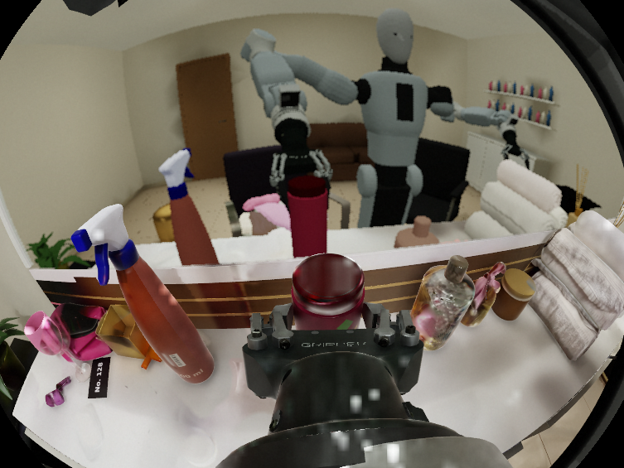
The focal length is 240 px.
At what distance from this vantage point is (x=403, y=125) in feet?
0.768

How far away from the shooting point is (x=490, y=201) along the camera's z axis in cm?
29.8

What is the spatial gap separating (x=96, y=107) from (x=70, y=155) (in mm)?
83

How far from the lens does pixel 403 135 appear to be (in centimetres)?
24.0

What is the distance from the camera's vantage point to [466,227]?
31.8 cm

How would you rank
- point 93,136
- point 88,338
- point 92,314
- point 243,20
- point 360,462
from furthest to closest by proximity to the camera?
point 92,314 > point 88,338 > point 93,136 > point 243,20 > point 360,462

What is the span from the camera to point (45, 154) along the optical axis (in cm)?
18.3

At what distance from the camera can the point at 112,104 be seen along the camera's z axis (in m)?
0.180

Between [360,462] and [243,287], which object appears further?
[243,287]

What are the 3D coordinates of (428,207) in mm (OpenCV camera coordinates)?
(151, -34, 292)

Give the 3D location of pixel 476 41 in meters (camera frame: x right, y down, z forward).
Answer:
(0.195, -0.226, 0.176)

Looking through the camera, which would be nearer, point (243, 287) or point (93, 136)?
point (93, 136)

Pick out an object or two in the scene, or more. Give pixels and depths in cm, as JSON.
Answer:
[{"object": "rolled towel", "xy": [568, 325], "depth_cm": 25.1}, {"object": "reddish-brown spray bottle", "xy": [148, 301], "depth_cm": 20.5}, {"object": "clear glass bottle", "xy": [440, 287], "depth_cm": 28.4}]

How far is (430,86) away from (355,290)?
0.742 feet

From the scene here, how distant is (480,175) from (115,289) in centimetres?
59.1

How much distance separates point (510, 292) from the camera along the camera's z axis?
327 mm

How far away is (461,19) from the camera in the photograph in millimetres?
163

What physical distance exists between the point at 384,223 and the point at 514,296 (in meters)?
0.299
